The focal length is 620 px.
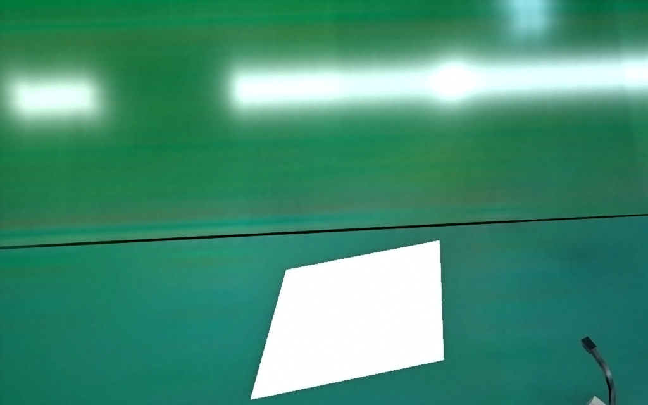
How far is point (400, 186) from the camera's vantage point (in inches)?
7.13

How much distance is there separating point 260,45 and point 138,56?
0.04m

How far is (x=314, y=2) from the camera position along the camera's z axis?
194 millimetres

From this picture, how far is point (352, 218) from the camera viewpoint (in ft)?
0.58

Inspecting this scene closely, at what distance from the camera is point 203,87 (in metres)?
0.19

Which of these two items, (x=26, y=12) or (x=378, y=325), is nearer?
(x=378, y=325)

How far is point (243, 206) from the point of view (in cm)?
17.8

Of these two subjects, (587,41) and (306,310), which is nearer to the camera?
(306,310)

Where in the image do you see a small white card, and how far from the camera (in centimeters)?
(375, 335), 16.9 centimeters

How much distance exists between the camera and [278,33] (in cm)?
19.1

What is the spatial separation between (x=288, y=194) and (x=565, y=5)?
107mm

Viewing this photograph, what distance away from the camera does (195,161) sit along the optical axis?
0.593ft

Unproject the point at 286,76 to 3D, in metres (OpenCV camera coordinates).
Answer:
(-0.011, -0.038, 0.188)

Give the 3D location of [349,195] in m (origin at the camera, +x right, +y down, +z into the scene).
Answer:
(0.007, -0.002, 0.180)

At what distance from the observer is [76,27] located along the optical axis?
0.622 ft

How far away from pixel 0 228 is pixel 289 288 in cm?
8.2

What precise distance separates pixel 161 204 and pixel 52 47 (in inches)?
2.36
